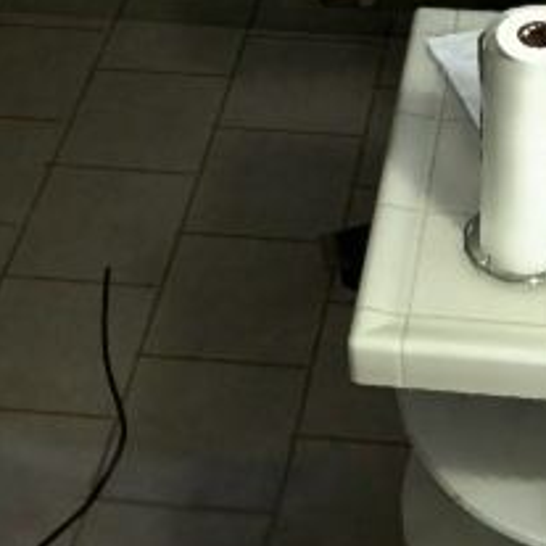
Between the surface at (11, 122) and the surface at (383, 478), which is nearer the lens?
surface at (383, 478)

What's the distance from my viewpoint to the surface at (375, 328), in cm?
162

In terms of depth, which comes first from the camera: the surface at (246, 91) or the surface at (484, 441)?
surface at (484, 441)

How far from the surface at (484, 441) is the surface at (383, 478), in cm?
75

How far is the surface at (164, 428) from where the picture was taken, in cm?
276

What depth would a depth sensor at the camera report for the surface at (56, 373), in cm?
287

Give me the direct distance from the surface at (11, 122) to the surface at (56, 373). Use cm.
70

